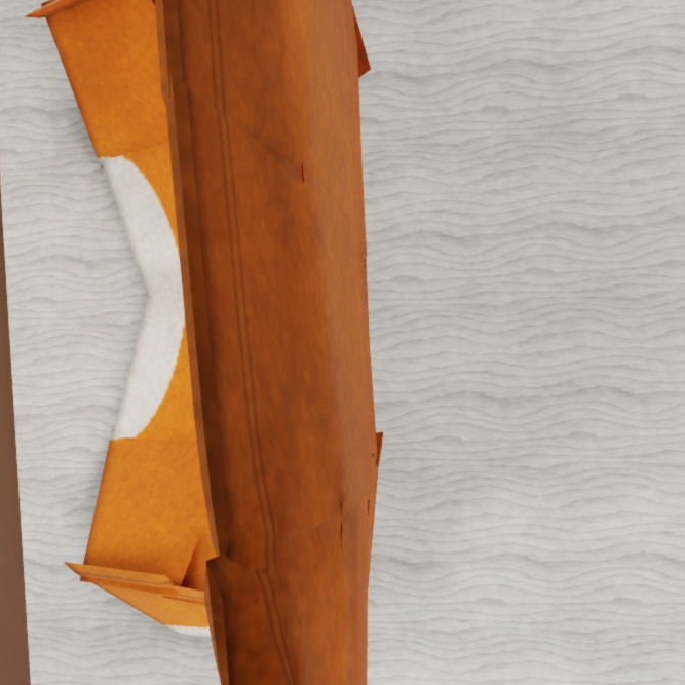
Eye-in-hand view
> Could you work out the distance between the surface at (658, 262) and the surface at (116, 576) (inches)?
11.6
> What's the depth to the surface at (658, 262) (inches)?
19.5
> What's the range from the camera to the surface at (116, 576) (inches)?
18.4
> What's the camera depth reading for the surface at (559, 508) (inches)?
19.5
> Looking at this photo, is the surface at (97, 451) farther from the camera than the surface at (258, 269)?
Yes
